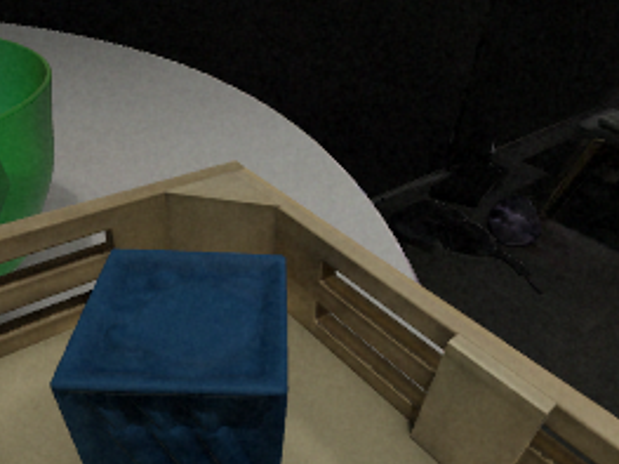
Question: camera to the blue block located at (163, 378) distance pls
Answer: 0.11 meters.

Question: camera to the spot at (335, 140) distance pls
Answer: 1.52 meters.

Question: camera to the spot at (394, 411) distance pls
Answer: 0.17 meters.

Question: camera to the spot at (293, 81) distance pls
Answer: 1.30 meters.

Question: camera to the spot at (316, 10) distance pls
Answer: 1.25 meters.

